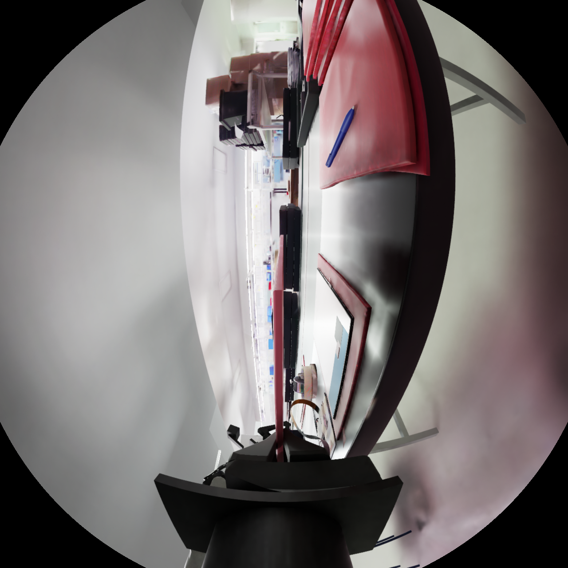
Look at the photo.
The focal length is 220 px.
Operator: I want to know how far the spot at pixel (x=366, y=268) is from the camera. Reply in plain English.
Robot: The spot at pixel (x=366, y=268) sits 18.9 cm from the camera.
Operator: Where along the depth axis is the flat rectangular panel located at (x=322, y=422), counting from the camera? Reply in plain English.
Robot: From where the picture was taken, the flat rectangular panel located at (x=322, y=422) is about 32.3 cm away.
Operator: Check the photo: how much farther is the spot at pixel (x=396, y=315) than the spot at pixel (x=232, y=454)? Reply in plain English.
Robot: The distance from the camera to the spot at pixel (x=396, y=315) minus the distance to the spot at pixel (x=232, y=454) comes out to 4.8 cm.
